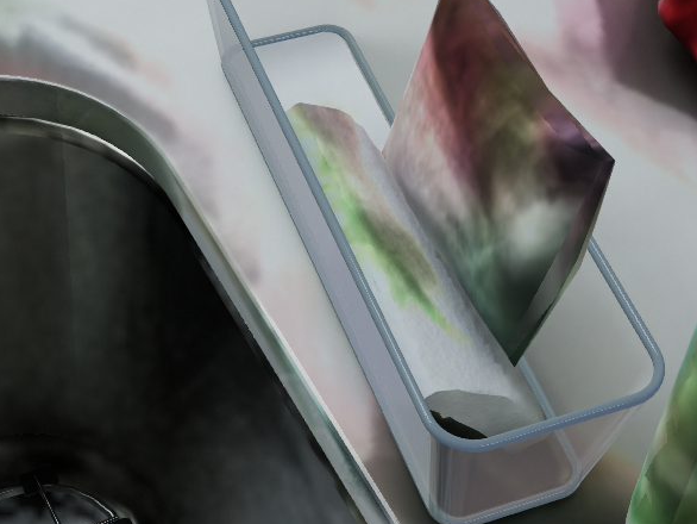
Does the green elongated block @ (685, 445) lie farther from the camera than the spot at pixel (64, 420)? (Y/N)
N

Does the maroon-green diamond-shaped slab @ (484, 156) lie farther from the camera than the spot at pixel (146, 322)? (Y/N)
N

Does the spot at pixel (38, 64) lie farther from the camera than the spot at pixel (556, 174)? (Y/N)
Y

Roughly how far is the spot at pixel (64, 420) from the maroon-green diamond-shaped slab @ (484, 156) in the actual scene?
About 33.6 centimetres

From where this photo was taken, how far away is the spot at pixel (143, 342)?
About 72.0 centimetres

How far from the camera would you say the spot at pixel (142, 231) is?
About 66.8 centimetres

